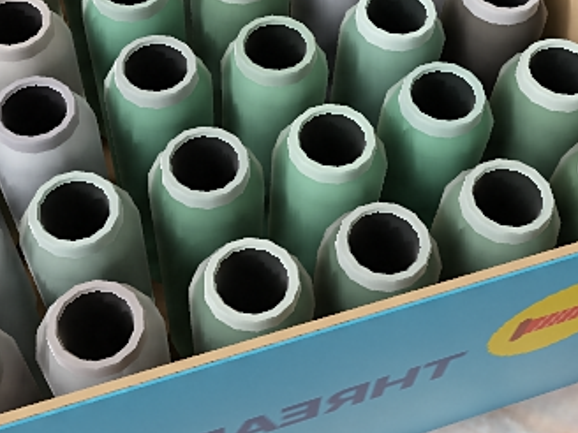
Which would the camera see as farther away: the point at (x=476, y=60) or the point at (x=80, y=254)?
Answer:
point at (x=476, y=60)
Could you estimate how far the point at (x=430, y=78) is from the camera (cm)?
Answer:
13.5
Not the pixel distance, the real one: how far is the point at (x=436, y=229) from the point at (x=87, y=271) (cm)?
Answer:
4.9
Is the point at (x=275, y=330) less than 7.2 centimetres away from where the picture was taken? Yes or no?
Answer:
no
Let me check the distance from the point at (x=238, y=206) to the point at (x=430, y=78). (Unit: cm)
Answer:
3.6
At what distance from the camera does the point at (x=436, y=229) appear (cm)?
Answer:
13.0
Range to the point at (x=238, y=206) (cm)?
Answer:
12.3
